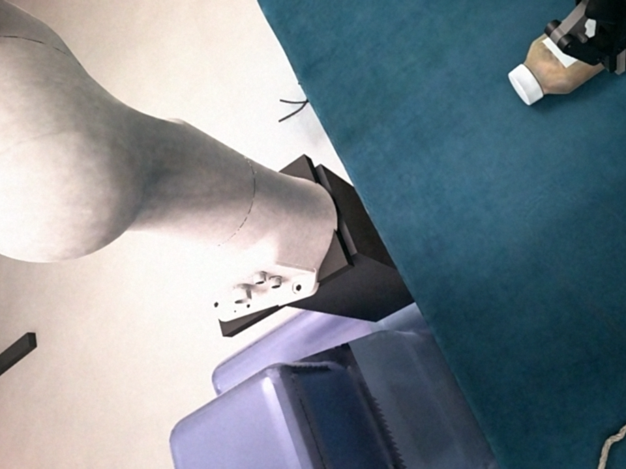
Input: In three-dimensional space, how far apart are the surface at column 308, row 397 and the surface at column 476, row 253? Give it in cm.
Output: 26.3
Input: Is the camera more than 30 centimetres away from the surface at column 492, row 70?
Output: Yes.
Input: Estimate the distance from the camera to the surface at column 308, row 397. Give it in cm.
Output: 57.0
Input: How far is the surface at column 463, row 294 from me, looking through this camera? Give it in cm.
Output: 48.9
Input: Camera distance of the surface at column 476, row 253? Give it in cm.
Output: 49.2
Input: What's the length of the vector from the surface at column 492, row 70 to the surface at column 242, row 203? Give it in cm.
Output: 32.6
Input: At what distance from the camera does the surface at column 517, row 222 appear? Give it in cm.
Output: 47.6
Input: Estimate the camera's range to the surface at column 242, row 203. Give it in cm.
Output: 46.4
